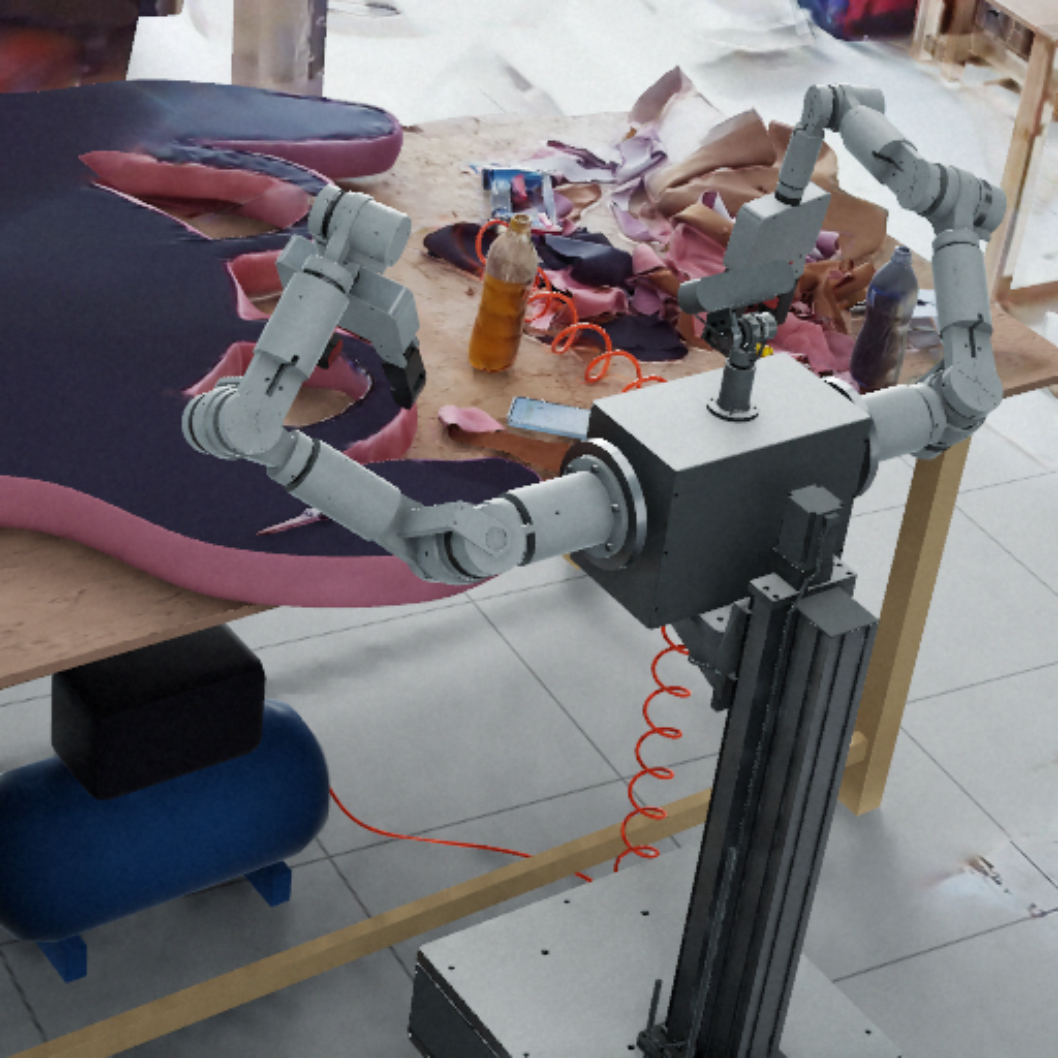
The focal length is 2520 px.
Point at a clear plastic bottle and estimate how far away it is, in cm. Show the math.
Location: (501, 352)
Edges: (481, 295), (526, 305)
Apparent span = √((526 − 481)² + (305 − 295)²) = 46 px
Physical span ≈ 7.1 cm
Depth = focal length × physical span / apparent span = 2520 × 7.1 / 46 = 389.0 cm
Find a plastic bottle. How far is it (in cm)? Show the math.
Location: (891, 327)
Edges: (869, 388), (906, 246)
Apparent span = √((906 − 869)² + (388 − 246)²) = 147 px
Physical span ≈ 24.2 cm
Depth = focal length × physical span / apparent span = 2520 × 24.2 / 147 = 414.9 cm
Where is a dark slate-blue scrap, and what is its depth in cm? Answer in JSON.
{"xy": [598, 261], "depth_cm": 421.6}
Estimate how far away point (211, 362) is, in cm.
375.6
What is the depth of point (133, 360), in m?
3.733
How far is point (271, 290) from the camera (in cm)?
409.8
